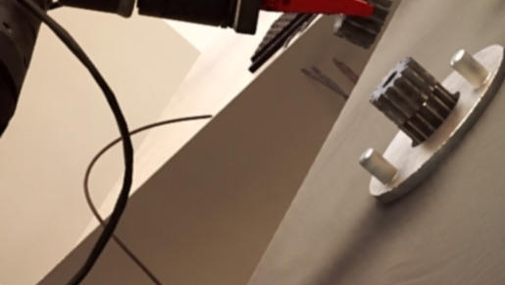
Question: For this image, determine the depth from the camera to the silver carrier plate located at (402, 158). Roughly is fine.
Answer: around 1.4 m

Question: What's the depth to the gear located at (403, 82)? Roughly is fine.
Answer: around 1.4 m

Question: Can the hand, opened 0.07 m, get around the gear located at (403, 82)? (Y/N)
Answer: Y

